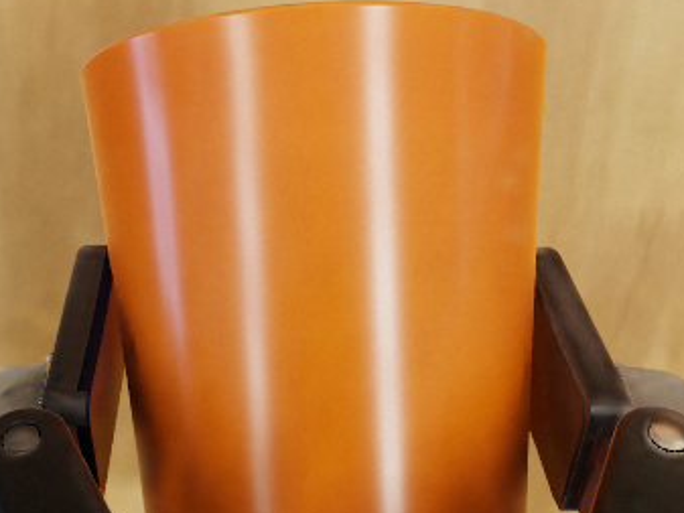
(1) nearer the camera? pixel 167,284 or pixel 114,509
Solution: pixel 167,284
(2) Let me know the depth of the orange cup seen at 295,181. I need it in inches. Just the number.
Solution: 4.7
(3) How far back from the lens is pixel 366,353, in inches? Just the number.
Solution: 4.8
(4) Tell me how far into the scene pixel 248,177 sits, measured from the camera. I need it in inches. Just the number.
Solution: 4.8
